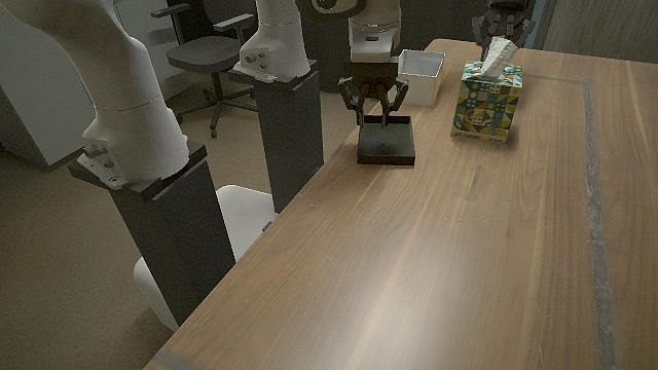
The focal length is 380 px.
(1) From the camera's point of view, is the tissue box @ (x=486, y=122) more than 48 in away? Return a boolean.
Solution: False
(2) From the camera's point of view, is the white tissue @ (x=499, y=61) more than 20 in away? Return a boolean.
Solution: True
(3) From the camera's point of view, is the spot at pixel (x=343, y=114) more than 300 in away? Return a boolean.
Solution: False
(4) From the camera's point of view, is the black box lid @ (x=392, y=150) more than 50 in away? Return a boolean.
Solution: False
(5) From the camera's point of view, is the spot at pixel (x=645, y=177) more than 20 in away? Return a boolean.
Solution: True
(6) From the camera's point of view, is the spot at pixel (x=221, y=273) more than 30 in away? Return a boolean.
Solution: True
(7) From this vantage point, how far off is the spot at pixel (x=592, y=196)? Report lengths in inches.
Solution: 25.9
